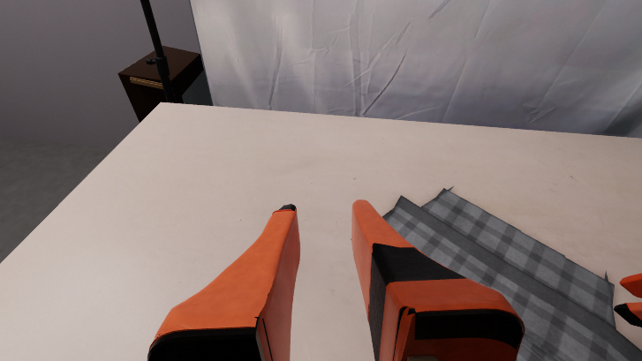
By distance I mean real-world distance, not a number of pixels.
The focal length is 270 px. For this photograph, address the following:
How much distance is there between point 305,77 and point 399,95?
267 mm

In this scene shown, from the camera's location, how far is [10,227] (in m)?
1.222

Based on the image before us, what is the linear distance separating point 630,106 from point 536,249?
696 millimetres

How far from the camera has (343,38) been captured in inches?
26.50

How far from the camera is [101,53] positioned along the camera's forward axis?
4.152 ft

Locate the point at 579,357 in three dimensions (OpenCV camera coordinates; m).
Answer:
(0.283, 0.194, 0.306)

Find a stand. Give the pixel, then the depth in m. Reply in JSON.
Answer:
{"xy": [159, 62], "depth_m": 0.672}

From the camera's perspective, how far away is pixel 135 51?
49.21 inches

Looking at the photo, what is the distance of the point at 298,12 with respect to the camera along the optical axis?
0.641 meters

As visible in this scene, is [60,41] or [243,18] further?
[60,41]

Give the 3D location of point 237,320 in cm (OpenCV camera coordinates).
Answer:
(-1.6, 2.8, 5.4)

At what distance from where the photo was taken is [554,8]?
0.613 metres

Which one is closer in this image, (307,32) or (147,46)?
(307,32)

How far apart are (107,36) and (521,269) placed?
168.4 centimetres

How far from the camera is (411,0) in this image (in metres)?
0.614

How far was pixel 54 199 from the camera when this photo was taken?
4.431 ft

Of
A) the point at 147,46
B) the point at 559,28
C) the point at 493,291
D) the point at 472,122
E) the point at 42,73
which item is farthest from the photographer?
the point at 42,73
